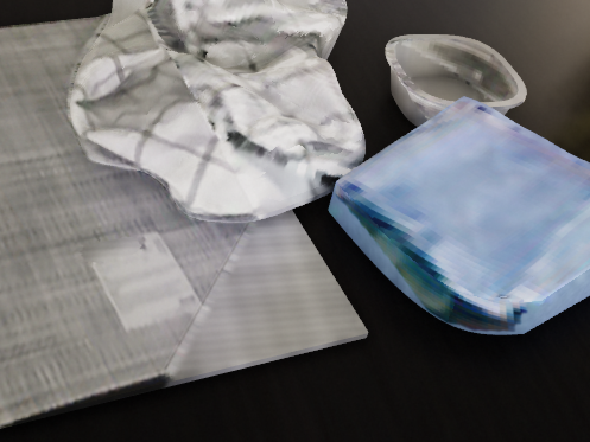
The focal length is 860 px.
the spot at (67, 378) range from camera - 15.5 inches
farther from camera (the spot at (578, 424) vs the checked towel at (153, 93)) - the checked towel at (153, 93)
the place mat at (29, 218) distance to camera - 18.3 inches
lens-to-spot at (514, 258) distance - 18.6 inches
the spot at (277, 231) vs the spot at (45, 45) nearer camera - the spot at (277, 231)
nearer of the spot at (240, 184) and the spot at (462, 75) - the spot at (240, 184)
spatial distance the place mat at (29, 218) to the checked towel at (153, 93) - 4.3 inches
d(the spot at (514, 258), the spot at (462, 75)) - 9.1 inches
